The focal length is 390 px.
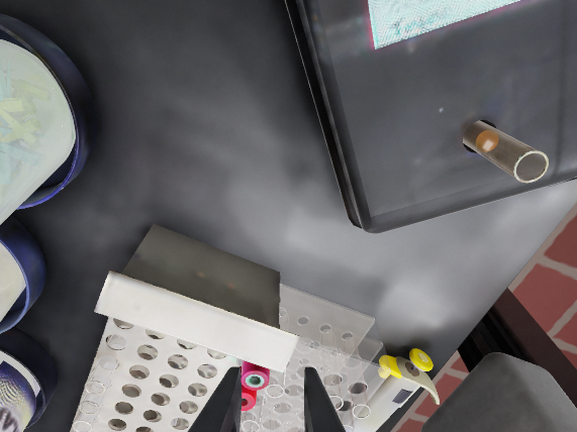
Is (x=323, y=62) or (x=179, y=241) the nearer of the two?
(x=323, y=62)

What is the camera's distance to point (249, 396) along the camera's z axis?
0.218m

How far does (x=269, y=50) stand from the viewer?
0.224m

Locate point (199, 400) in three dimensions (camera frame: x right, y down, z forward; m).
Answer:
(-0.059, 0.122, 0.262)

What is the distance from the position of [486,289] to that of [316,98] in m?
0.201

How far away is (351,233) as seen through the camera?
27.7cm

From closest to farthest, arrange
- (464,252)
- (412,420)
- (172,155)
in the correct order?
(172,155) < (464,252) < (412,420)

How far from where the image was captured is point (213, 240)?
278mm

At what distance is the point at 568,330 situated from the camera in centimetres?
151.4

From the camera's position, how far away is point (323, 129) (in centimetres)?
21.9

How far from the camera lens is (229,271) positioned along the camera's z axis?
0.264m

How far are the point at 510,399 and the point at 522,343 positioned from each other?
0.203 meters

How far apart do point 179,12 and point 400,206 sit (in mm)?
158

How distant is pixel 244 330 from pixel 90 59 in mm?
175

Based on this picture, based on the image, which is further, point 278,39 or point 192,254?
point 192,254

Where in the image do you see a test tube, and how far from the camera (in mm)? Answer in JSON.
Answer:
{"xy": [494, 143], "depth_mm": 150}

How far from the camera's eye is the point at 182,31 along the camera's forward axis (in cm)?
21.9

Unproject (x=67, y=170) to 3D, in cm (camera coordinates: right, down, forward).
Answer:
(-14.1, -2.9, 25.1)
